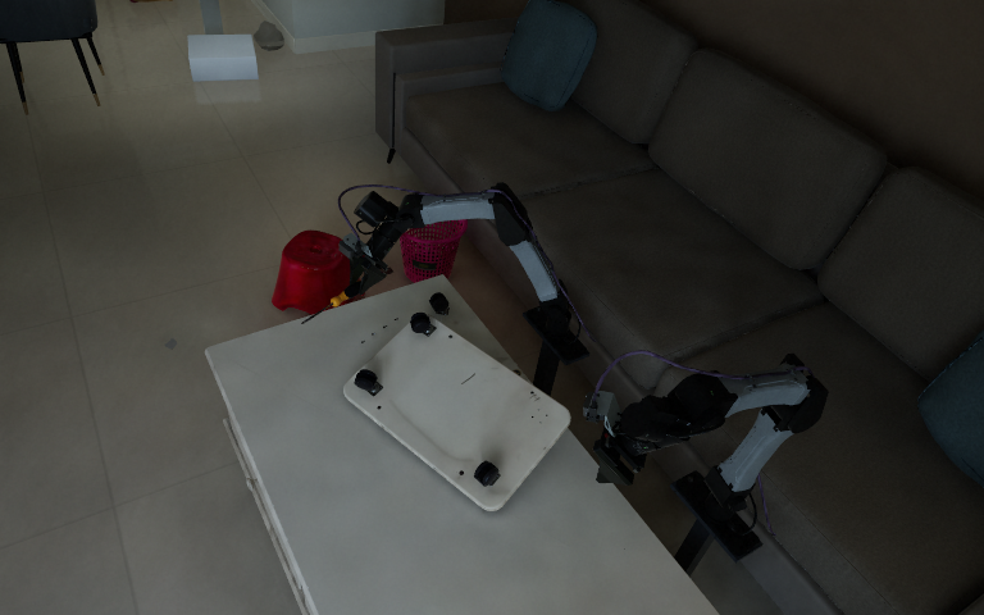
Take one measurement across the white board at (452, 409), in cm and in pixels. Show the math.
Physical span ≈ 29.9 cm
Endpoints: (416, 455), (494, 358)
Span in pixels = √((494 - 416)² + (455 - 358)²) = 124 px
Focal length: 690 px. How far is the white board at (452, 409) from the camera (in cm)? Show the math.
Depth = focal length · physical span / span in pixels = 690 · 29.9 / 124 = 166.4 cm
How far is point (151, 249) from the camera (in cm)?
261.4
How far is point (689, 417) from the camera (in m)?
1.141
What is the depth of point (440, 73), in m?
2.887
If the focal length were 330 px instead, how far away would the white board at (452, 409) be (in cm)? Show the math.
Depth = focal length · physical span / span in pixels = 330 · 29.9 / 124 = 79.6 cm
